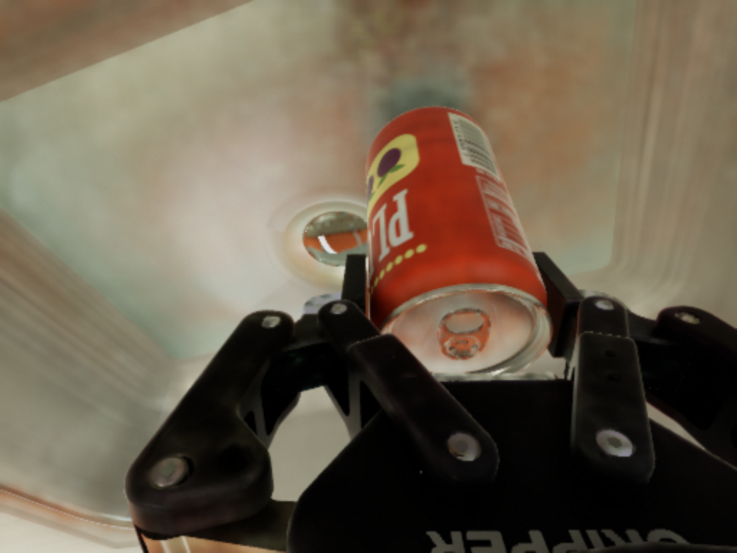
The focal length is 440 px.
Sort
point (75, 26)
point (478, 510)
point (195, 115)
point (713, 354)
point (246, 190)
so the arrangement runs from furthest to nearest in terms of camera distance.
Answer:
point (246, 190) > point (195, 115) > point (75, 26) > point (713, 354) > point (478, 510)

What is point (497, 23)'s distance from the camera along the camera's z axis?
182 millimetres

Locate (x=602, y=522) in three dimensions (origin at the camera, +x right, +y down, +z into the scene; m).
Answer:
(0.036, 0.038, 0.068)

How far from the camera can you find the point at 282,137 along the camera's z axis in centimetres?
21.8

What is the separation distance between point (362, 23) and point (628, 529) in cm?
18.7

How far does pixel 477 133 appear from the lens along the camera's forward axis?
0.577ft

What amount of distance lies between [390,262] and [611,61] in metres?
0.147

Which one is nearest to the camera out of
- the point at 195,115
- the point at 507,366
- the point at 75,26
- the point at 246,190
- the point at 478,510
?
the point at 478,510

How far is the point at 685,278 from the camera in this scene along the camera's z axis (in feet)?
0.858

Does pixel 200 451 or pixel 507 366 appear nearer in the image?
pixel 200 451

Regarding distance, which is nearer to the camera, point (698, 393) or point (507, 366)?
point (698, 393)

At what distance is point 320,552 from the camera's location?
0.064 metres

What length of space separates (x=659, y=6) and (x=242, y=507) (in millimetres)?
226

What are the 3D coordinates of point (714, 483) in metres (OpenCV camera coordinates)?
(0.058, 0.035, 0.073)

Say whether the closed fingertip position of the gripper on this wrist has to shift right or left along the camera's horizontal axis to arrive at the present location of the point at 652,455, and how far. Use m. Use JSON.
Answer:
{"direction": "right", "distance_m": 0.017}

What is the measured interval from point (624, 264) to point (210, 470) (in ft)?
0.930

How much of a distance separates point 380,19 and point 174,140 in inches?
4.49

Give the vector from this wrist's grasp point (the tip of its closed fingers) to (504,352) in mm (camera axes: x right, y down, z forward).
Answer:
(16, 27, -29)

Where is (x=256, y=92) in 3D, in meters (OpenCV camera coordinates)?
(-0.051, -0.084, 0.201)

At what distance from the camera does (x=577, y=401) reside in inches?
3.26

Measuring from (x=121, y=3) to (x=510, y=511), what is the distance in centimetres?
21.2

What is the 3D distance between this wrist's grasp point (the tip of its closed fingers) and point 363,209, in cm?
9.6

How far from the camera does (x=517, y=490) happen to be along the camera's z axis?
0.239ft

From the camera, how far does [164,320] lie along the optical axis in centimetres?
31.7

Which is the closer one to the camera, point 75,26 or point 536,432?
point 536,432

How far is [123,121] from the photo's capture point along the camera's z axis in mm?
209

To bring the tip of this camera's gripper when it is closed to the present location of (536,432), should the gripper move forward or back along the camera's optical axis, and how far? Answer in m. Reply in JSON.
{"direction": "back", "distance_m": 0.087}
